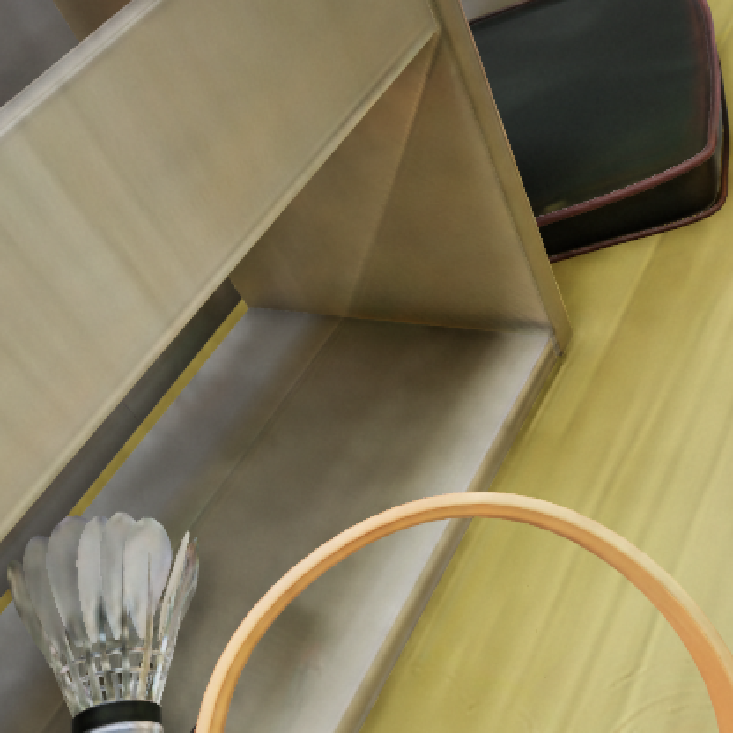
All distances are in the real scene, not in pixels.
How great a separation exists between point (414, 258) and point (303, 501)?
0.108 metres

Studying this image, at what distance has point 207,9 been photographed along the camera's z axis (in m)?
0.212

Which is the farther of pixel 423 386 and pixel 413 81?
pixel 423 386

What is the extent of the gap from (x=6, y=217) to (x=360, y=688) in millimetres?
182

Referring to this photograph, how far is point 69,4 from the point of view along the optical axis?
365 millimetres

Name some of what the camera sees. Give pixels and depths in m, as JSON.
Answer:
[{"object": "orange ring", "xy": [682, 608], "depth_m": 0.117}, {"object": "white shuttlecock", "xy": [83, 585], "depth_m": 0.290}]

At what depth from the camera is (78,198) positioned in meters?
0.191

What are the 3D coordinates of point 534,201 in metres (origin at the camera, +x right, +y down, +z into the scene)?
(0.077, -0.076, 0.418)

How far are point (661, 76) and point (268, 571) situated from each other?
1.015ft

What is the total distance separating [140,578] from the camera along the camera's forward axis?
0.299 m

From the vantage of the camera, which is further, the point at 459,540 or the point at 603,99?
the point at 603,99

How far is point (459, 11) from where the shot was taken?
0.288m

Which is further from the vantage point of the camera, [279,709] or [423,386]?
[423,386]

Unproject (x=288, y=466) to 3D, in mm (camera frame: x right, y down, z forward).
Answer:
(-32, 40, 372)

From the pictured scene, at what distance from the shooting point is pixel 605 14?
1.751ft

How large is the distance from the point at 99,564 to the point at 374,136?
0.576 ft

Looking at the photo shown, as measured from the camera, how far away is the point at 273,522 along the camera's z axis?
352 millimetres

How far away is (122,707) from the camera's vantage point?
0.283 metres
